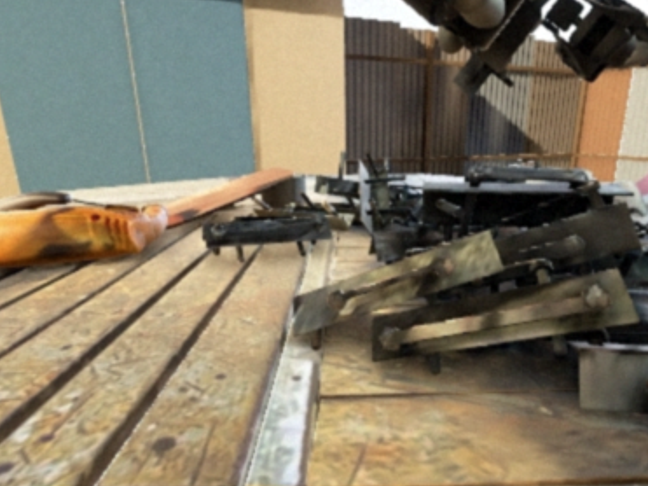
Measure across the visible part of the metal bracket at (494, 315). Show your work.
Physical size ≈ 14.9 cm
Edge pixels: (372, 336), (628, 293)
Apparent size = √((628 - 372)² + (336 - 293)²) = 260 px
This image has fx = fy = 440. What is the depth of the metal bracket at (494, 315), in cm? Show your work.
Distance = focal length · physical size / apparent size = 440 · 14.9 / 260 = 25.2 cm
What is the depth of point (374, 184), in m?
0.700
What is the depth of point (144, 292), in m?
0.412
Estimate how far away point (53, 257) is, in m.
0.476
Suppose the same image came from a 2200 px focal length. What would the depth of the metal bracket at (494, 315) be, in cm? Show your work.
Distance = focal length · physical size / apparent size = 2200 · 14.9 / 260 = 126.1 cm
